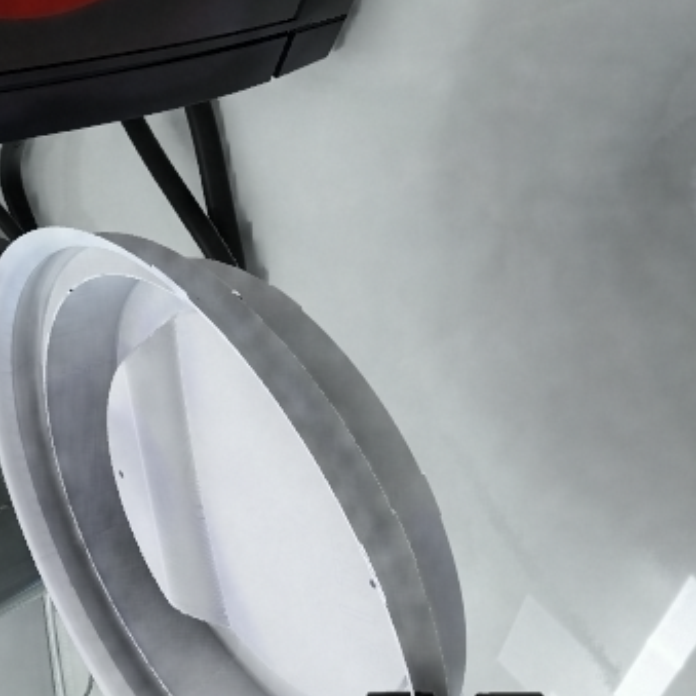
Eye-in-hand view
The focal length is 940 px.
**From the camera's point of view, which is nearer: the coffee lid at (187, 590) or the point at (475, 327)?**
The coffee lid at (187, 590).

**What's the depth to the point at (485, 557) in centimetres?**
~22.6 centimetres.

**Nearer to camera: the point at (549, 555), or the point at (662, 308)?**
The point at (662, 308).

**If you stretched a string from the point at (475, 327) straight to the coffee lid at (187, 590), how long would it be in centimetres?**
~8.3 centimetres.

